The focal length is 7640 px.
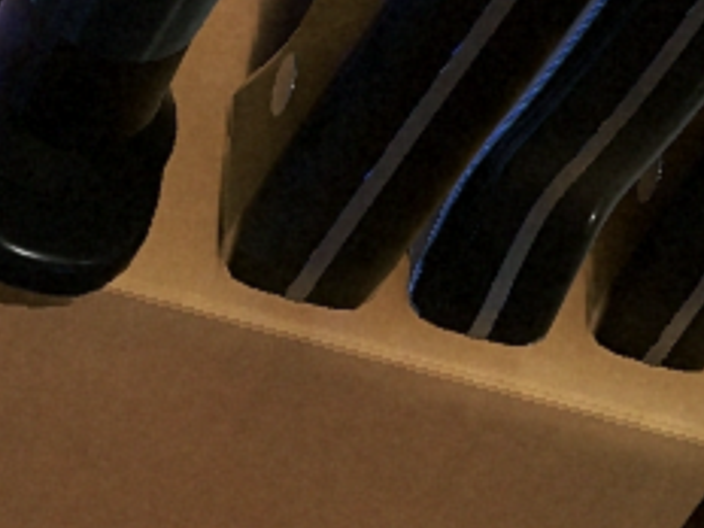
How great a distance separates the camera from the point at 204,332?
2.166 feet

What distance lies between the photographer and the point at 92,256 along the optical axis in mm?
650

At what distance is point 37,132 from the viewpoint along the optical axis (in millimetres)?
649

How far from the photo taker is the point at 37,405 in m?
0.671

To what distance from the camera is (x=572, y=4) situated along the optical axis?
624 mm

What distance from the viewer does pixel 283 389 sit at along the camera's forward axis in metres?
0.667

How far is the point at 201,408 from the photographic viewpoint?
0.670m

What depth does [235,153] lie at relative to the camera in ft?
2.174

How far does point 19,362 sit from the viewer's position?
666mm
